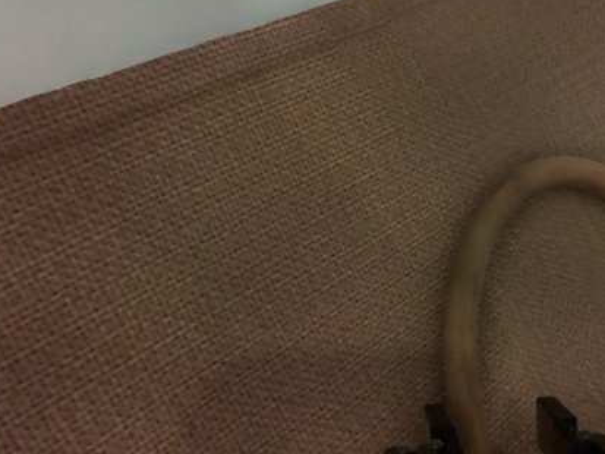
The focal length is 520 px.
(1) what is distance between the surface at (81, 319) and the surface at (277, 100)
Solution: The distance of the surface at (81, 319) from the surface at (277, 100) is about 0.097 m.
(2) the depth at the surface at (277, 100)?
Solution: The surface at (277, 100) appears at a camera distance of 0.191 m.
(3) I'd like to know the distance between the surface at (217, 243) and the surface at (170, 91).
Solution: distance from the surface at (217, 243) to the surface at (170, 91) is roughly 0.052 m
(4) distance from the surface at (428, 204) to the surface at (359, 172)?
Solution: The direct distance between the surface at (428, 204) and the surface at (359, 172) works out to 0.033 m.
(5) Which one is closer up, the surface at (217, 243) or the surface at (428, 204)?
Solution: Comparing the surface at (217, 243) with the surface at (428, 204), the nearer to the camera is the surface at (217, 243).
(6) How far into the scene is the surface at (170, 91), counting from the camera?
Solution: The distance from the camera to the surface at (170, 91) is 0.176 m.
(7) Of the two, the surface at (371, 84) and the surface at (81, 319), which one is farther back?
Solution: Between the surface at (371, 84) and the surface at (81, 319), the object deeper in the scene is the surface at (371, 84).
